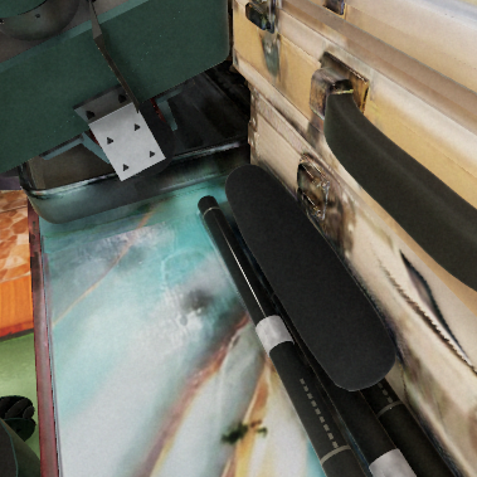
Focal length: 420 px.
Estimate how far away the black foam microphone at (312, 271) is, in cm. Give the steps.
Actual size: about 5.3 cm
Edge pixels: (277, 295), (336, 255)
Size in pixels = sqrt((336 - 277)^2 + (295 - 255)^2) = 71 px
Depth = focal length * actual size / size in pixels = 420 * 5.3 / 71 = 31.4 cm
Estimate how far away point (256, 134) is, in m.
0.406
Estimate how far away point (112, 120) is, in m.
0.223
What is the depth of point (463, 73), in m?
0.149
